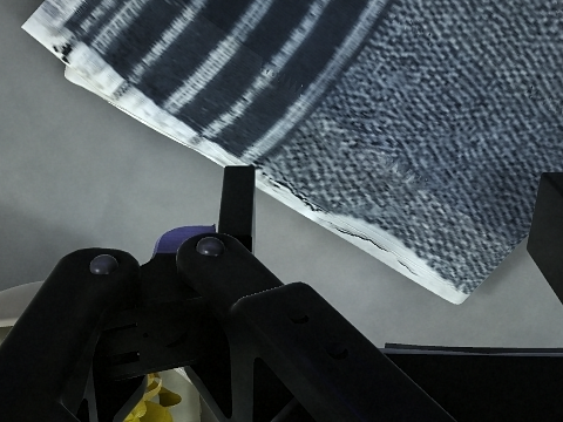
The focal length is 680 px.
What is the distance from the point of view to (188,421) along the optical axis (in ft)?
1.01

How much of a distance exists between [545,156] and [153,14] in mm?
168

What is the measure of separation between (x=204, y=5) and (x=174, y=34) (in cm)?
1.6

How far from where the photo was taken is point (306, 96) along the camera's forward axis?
0.27m

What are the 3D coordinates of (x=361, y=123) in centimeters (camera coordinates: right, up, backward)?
(3.2, 3.5, -27.8)

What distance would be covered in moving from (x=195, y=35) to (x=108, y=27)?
0.108 ft

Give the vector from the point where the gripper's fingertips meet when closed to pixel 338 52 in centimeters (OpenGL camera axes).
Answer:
(-0.5, 5.8, -9.8)

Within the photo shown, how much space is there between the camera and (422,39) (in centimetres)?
26.8

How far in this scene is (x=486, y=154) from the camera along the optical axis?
28.5cm

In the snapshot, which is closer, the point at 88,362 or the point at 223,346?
the point at 88,362

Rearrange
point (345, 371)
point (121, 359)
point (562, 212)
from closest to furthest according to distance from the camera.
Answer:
point (345, 371) < point (121, 359) < point (562, 212)

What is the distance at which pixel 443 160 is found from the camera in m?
0.29

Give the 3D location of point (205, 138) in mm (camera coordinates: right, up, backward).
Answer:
(-31, 29, -275)

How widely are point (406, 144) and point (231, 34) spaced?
8.4cm

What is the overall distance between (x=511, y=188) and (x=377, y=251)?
2.44 inches

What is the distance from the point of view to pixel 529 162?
0.937 ft

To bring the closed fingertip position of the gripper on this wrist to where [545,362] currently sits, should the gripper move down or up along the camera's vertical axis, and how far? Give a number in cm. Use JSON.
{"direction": "down", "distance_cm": 2.6}

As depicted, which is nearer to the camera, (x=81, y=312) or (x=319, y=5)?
(x=81, y=312)

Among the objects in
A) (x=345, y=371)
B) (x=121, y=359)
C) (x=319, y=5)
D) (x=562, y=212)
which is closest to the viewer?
(x=345, y=371)

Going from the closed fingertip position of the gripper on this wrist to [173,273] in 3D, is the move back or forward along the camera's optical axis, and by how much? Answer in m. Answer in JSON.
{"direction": "back", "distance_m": 0.050}

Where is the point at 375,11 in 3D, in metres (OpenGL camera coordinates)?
(0.036, 0.077, -0.266)

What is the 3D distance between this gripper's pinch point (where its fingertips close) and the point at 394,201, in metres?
0.12

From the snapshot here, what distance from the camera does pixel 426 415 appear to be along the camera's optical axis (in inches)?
3.08

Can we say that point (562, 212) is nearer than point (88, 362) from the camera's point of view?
No

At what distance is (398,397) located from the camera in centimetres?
8.1

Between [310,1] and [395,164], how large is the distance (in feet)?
0.24

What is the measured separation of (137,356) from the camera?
0.12 metres
